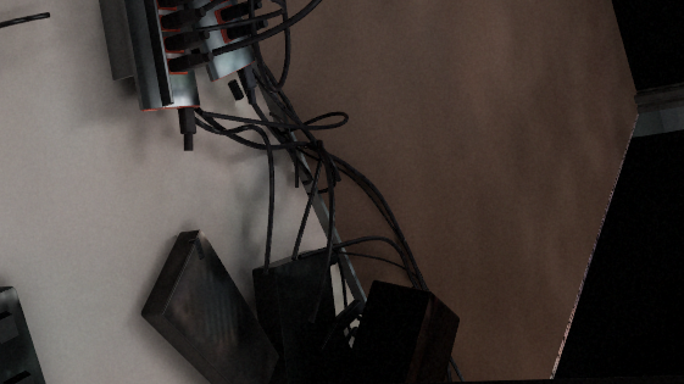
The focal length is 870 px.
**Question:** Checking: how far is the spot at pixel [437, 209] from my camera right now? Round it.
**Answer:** 1.03 meters

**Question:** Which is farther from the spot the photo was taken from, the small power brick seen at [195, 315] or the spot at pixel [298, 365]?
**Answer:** the spot at pixel [298, 365]

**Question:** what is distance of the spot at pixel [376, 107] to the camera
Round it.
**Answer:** 0.93 meters

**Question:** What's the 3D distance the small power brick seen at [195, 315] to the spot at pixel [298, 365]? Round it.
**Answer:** 0.13 meters

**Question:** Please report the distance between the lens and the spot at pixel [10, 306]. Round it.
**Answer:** 0.49 meters

